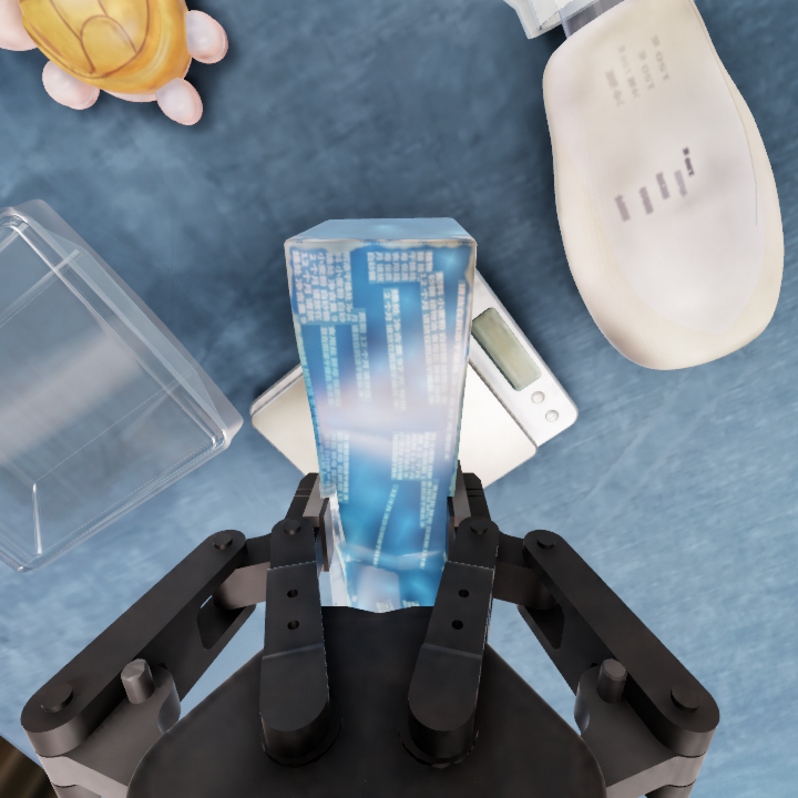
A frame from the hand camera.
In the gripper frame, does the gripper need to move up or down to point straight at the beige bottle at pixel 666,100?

up

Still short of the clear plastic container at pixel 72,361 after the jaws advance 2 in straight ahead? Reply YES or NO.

NO

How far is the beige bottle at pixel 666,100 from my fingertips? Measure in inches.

6.1

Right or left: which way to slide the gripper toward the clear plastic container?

left

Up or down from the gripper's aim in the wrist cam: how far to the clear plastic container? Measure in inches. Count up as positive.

+1.5

